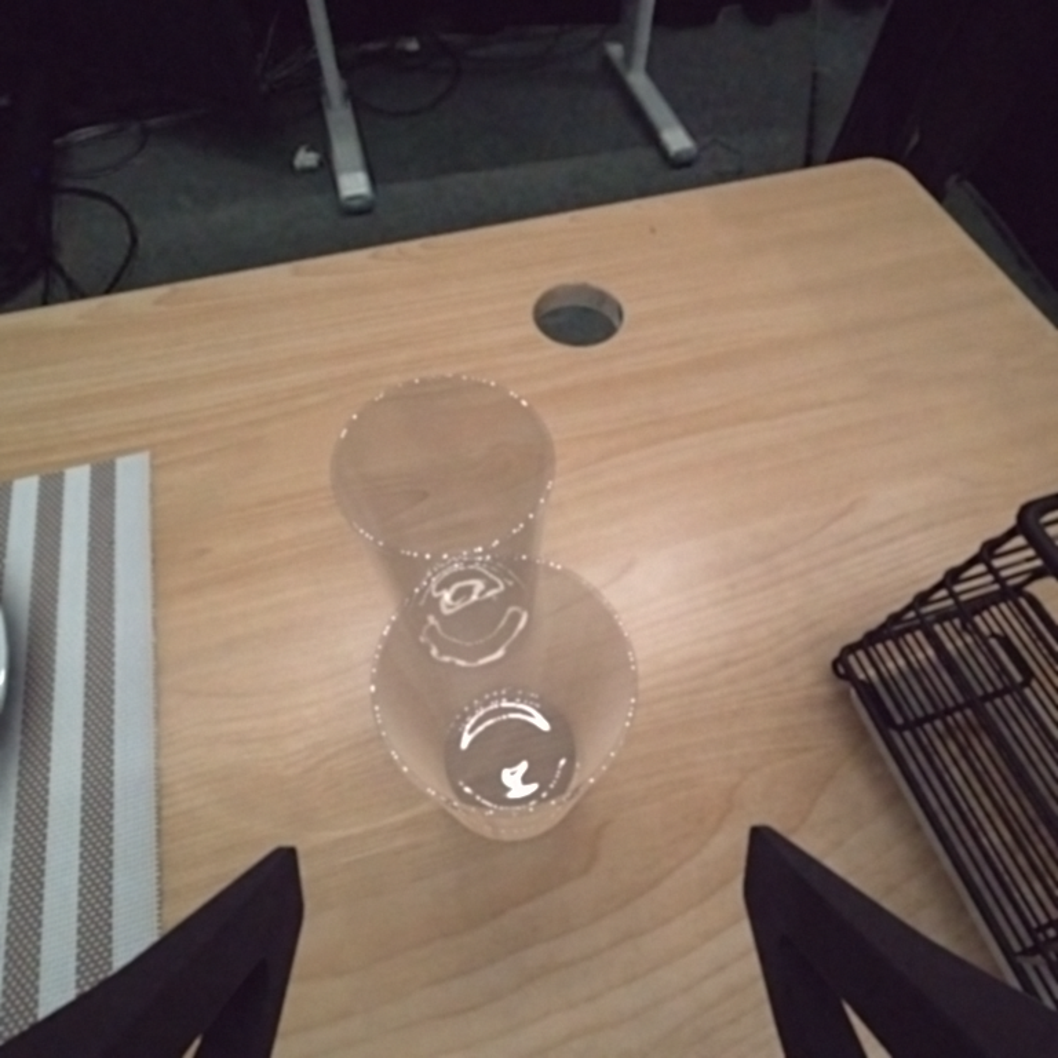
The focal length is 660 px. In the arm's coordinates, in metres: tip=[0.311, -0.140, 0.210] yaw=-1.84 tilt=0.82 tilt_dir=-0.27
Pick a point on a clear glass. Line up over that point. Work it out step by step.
Clear glass: pixel (515, 743)
Going straight down, the gripper lands at: (521, 883)
Gap right in the picture ≈ -0.001 m
Gap up in the picture ≈ 0.046 m
Picture right, in the arm's axes = (cos(yaw), sin(yaw)) = (cos(-1.84), sin(-1.84)) = (-0.266, -0.964)
Picture up, in the arm's axes = (-sin(yaw), cos(yaw)) = (0.964, -0.266)
Move = gap right · picture right + gap up · picture up = -0.001 · (-0.266, -0.964) + 0.046 · (0.964, -0.266) = (0.045, -0.011) m
Target = tip + move = (0.311, -0.140) + (0.045, -0.011) = (0.356, -0.151) m
Distance to move = √(0.045² + (-0.011)²) = 0.046 m
Already lined up (within 0.02 m)? 0.046 ≥ 0.02, so no
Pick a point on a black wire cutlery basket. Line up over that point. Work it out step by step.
Black wire cutlery basket: pixel (1006, 652)
Going straight down, the gripper lands at: (521, 883)
Gap right in the picture ≈ 0.175 m
Gap up in the picture ≈ 0.071 m
Picture right, in the arm's axes = (cos(yaw), sin(yaw)) = (cos(-1.84), sin(-1.84)) = (-0.266, -0.964)
Picture up, in the arm's axes = (-sin(yaw), cos(yaw)) = (0.964, -0.266)
Move = gap right · picture right + gap up · picture up = 0.175 · (-0.266, -0.964) + 0.071 · (0.964, -0.266) = (0.022, -0.188) m
Target = tip + move = (0.311, -0.140) + (0.022, -0.188) = (0.333, -0.328) m
Distance to move = √(0.022² + (-0.188)²) = 0.189 m
Already lined up (within 0.02 m)? 0.189 ≥ 0.02, so no
